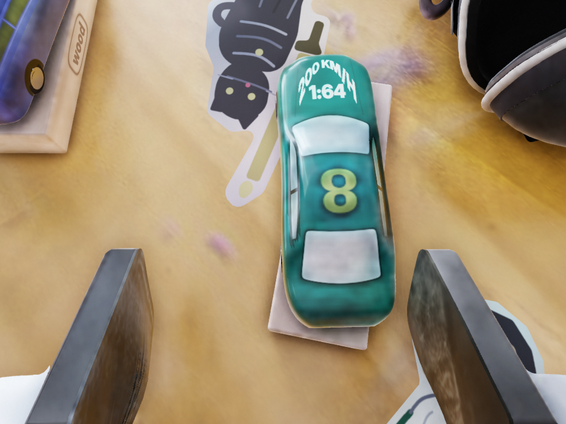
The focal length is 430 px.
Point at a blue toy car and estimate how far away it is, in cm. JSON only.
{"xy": [0, 57], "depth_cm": 11.7}
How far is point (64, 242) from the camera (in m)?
0.130
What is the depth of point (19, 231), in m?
0.131
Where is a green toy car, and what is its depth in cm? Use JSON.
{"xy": [360, 286], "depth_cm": 9.6}
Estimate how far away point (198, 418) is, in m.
0.112
